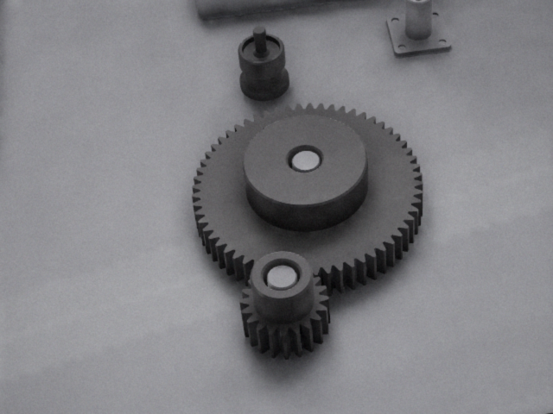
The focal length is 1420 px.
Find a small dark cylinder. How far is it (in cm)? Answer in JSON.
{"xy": [256, 59], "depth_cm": 41.4}
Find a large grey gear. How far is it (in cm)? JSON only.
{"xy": [267, 201], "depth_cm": 37.0}
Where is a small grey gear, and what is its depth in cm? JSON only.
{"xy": [296, 310], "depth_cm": 35.1}
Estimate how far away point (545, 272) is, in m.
0.37
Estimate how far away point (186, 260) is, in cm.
38.3
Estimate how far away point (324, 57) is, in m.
0.43
